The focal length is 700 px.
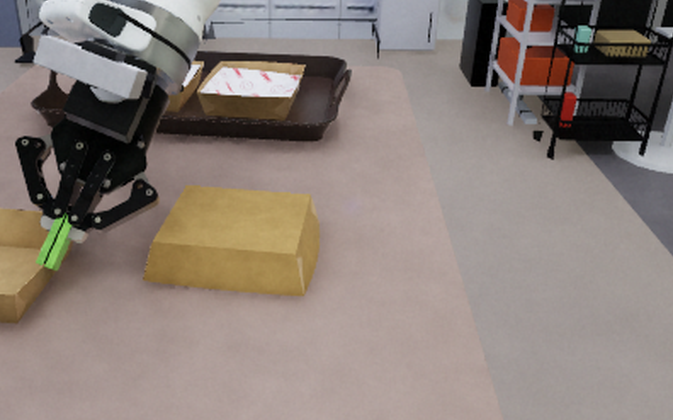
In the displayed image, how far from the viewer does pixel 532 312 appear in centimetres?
211.5

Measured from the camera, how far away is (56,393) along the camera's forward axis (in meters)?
0.469

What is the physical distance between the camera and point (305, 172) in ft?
2.613

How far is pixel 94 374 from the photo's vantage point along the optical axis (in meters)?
0.488

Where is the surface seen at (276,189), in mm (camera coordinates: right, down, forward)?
(-66, -22, 756)

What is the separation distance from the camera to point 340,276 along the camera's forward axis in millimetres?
616

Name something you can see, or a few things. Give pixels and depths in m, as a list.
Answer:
- brown paper box (230, 228): 0.606 m

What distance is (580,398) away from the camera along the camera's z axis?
1808 millimetres

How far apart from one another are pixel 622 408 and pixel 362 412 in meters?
1.514

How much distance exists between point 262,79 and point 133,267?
0.478 metres

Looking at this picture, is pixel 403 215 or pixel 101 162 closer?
pixel 101 162

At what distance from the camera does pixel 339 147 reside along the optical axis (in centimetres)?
86.4

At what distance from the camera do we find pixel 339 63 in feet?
3.527

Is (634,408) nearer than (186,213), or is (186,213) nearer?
(186,213)

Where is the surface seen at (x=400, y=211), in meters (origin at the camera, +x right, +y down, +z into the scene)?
(0.064, 0.002, 0.725)

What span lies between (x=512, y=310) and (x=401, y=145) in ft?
4.480

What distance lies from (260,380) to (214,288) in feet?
0.381

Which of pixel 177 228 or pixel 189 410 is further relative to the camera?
pixel 177 228
